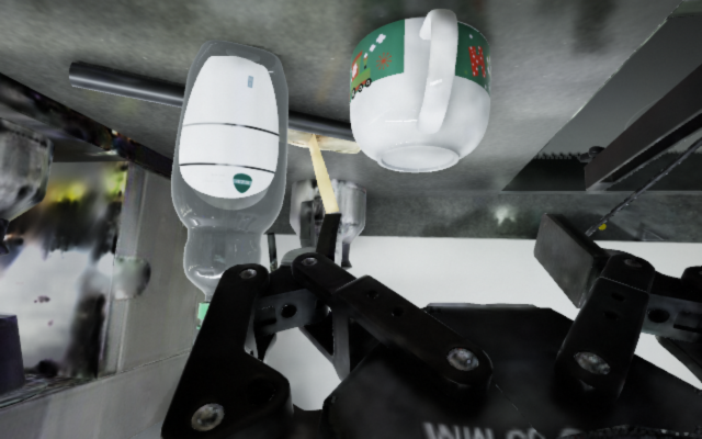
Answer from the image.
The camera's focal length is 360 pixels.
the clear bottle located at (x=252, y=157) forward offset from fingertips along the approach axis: 122 millimeters
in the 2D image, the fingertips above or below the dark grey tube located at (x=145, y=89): below
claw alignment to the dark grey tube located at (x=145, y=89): 252 millimeters to the left, 36 millimeters up
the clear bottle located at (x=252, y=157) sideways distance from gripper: 122 millimeters to the left
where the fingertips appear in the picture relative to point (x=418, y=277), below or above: above
